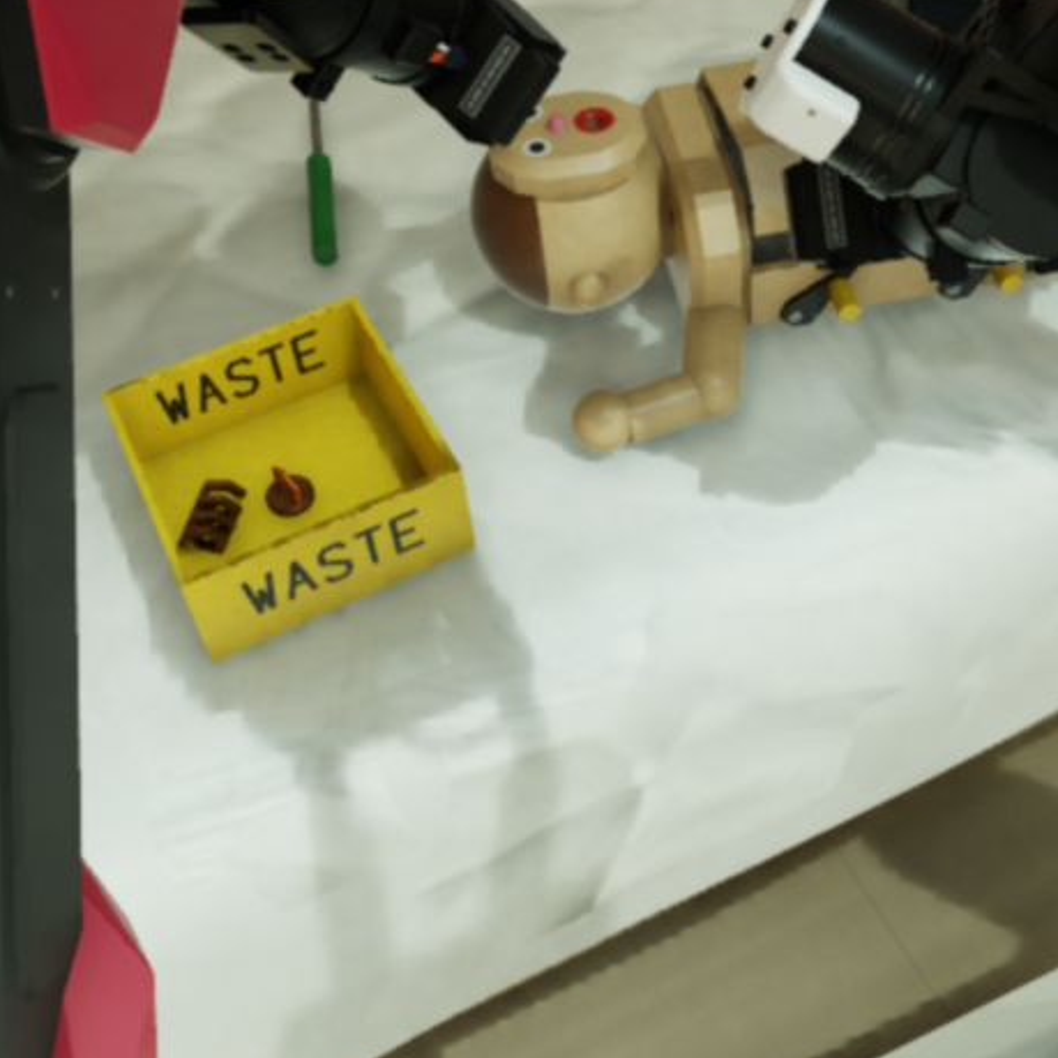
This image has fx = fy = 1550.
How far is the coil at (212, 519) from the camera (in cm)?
72.2
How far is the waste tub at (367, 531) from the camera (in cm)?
71.4
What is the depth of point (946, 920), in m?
1.175
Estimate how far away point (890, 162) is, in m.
0.522
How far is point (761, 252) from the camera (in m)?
0.772
